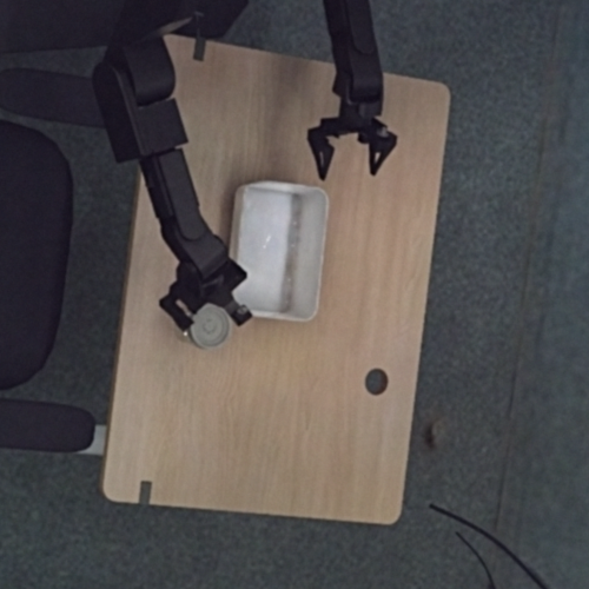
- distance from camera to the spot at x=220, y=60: 15.1 feet
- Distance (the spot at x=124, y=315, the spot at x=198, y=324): 0.4 feet
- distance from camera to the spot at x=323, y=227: 15.2 feet
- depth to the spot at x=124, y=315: 14.9 feet
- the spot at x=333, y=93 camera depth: 15.5 feet
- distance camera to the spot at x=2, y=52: 15.7 feet
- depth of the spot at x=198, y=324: 14.8 feet
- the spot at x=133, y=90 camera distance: 13.9 feet
